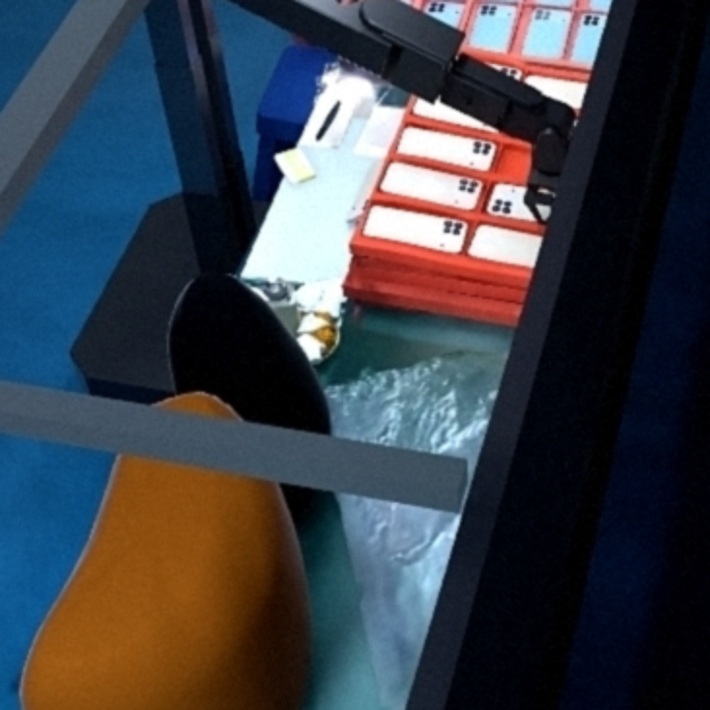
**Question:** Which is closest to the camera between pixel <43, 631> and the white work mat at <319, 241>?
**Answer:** pixel <43, 631>

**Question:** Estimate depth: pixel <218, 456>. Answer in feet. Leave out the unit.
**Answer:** 3.6

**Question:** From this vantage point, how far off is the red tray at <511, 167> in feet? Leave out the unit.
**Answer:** 8.3

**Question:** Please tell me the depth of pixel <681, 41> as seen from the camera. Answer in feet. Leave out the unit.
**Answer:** 9.0

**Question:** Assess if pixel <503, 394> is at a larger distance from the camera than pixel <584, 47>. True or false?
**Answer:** false

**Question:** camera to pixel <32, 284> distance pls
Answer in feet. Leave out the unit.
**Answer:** 12.0

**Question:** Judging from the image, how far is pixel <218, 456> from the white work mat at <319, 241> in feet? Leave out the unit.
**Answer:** 5.1

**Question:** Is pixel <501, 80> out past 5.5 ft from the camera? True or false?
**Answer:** true

